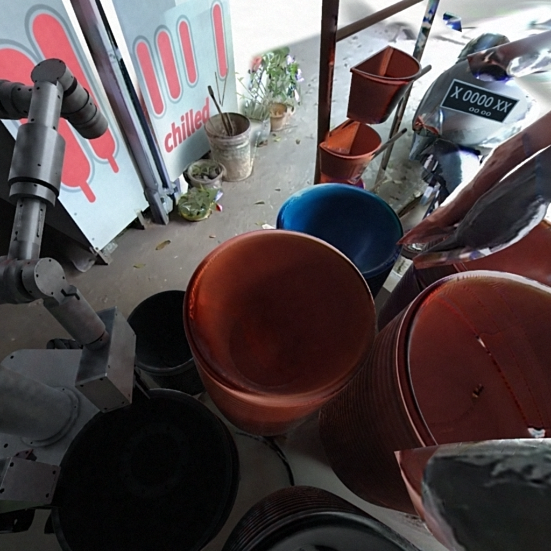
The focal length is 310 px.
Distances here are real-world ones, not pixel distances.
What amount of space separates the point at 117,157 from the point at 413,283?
1.578m

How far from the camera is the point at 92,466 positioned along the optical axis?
2.015ft

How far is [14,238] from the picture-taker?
407mm

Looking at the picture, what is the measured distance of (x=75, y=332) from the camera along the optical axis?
0.441 metres

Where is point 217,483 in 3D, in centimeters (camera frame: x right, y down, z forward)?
(-11.4, 41.0, 60.9)

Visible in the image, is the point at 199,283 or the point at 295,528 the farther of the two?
the point at 199,283

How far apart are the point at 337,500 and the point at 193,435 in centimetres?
42.4

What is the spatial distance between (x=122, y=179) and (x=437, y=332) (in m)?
1.723

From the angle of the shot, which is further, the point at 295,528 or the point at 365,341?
the point at 365,341

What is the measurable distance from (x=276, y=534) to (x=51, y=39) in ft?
5.446

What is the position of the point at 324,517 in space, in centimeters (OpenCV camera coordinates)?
(5.5, 27.3, 34.8)

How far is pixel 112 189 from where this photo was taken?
5.419 feet

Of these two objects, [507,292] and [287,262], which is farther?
[287,262]

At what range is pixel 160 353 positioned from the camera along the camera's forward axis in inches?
46.88

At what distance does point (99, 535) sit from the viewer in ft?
1.834

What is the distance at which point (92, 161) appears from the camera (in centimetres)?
149.0

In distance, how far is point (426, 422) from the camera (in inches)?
19.58
